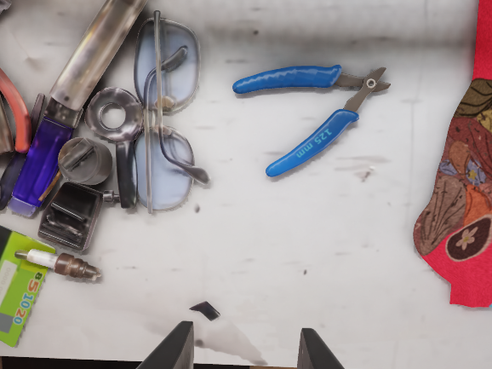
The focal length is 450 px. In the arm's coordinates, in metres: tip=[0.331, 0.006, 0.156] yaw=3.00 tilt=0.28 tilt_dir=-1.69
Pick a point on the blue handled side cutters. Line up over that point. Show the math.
Blue handled side cutters: pixel (269, 81)
Spot straight below the gripper: (255, 189)
Gap right in the image ≈ 0.006 m
Gap up in the image ≈ 0.081 m
Image right, in the arm's axes = (cos(yaw), sin(yaw)) = (cos(3.00), sin(3.00)) = (-0.990, 0.141)
Image up, in the arm's axes = (-sin(yaw), cos(yaw)) = (-0.141, -0.990)
Move = gap right * image right + gap up * image up = 0.006 * (-0.990, 0.141) + 0.081 * (-0.141, -0.990) = (-0.017, -0.079) m
Target = tip + move = (0.331, 0.006) + (-0.017, -0.079) = (0.314, -0.073) m
Length of the move = sqrt((-0.017)^2 + (-0.079)^2) = 0.081 m
Lined up already (within 0.02 m)? 0.081 >= 0.02, so no
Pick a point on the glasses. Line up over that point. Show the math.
Glasses: pixel (169, 52)
Spot straight below the gripper: (255, 189)
Gap right in the image ≈ -0.069 m
Gap up in the image ≈ 0.098 m
Image right, in the arm's axes = (cos(yaw), sin(yaw)) = (cos(3.00), sin(3.00)) = (-0.990, 0.141)
Image up, in the arm's axes = (-sin(yaw), cos(yaw)) = (-0.141, -0.990)
Move = gap right * image right + gap up * image up = -0.069 * (-0.990, 0.141) + 0.098 * (-0.141, -0.990) = (0.054, -0.107) m
Target = tip + move = (0.331, 0.006) + (0.054, -0.107) = (0.385, -0.101) m
Length of the move = sqrt(0.054^2 + (-0.107)^2) = 0.120 m
Lined up already (within 0.02 m)? 0.120 >= 0.02, so no
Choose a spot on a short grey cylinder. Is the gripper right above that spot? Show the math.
Short grey cylinder: pixel (92, 165)
Spot straight below the gripper: (255, 189)
Gap right in the image ≈ -0.120 m
Gap up in the image ≈ 0.014 m
Image right, in the arm's axes = (cos(yaw), sin(yaw)) = (cos(3.00), sin(3.00)) = (-0.990, 0.141)
Image up, in the arm's axes = (-sin(yaw), cos(yaw)) = (-0.141, -0.990)
Move = gap right * image right + gap up * image up = -0.120 * (-0.990, 0.141) + 0.014 * (-0.141, -0.990) = (0.117, -0.031) m
Target = tip + move = (0.331, 0.006) + (0.117, -0.031) = (0.448, -0.025) m
Length of the move = sqrt(0.117^2 + (-0.031)^2) = 0.121 m
Lined up (within 0.02 m)? 0.121 >= 0.02, so no
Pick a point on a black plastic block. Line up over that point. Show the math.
Black plastic block: pixel (69, 212)
Spot straight below the gripper: (255, 189)
Gap right in the image ≈ -0.140 m
Gap up in the image ≈ -0.023 m
Image right, in the arm's axes = (cos(yaw), sin(yaw)) = (cos(3.00), sin(3.00)) = (-0.990, 0.141)
Image up, in the arm's axes = (-sin(yaw), cos(yaw)) = (-0.141, -0.990)
Move = gap right * image right + gap up * image up = -0.140 * (-0.990, 0.141) + (-0.023) * (-0.141, -0.990) = (0.142, 0.003) m
Target = tip + move = (0.331, 0.006) + (0.142, 0.003) = (0.473, 0.009) m
Length of the move = sqrt(0.142^2 + 0.003^2) = 0.142 m
Lined up already (within 0.02 m)? 0.142 >= 0.02, so no
